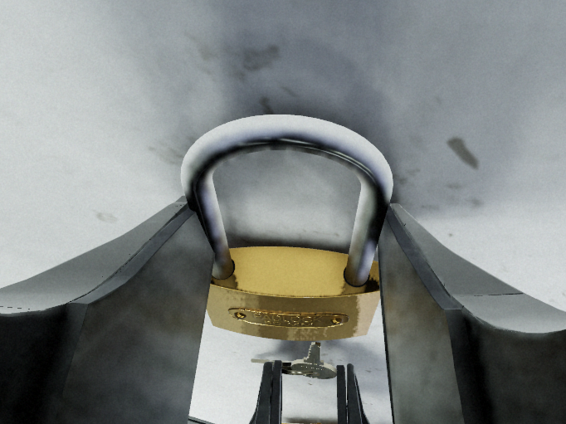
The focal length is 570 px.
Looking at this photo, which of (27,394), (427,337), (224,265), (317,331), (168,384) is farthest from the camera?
(317,331)

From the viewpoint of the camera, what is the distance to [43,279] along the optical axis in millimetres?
91

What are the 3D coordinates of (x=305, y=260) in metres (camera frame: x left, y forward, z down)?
(-0.007, 0.173, 0.015)

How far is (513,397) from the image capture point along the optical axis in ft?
0.203

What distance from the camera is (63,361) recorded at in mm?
73

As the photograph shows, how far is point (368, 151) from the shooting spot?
113 millimetres

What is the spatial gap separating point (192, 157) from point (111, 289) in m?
0.040

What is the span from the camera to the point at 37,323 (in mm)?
70

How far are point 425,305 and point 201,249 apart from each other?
0.214 feet

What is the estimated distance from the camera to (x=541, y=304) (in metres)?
0.081

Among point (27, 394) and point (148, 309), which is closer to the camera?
point (27, 394)

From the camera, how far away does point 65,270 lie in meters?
0.096

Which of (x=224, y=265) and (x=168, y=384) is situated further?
(x=224, y=265)

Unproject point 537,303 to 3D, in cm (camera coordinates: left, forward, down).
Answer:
(-3.7, 8.2, 1.3)

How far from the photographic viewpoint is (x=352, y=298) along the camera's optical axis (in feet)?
0.558

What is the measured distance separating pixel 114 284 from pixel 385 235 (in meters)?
0.072
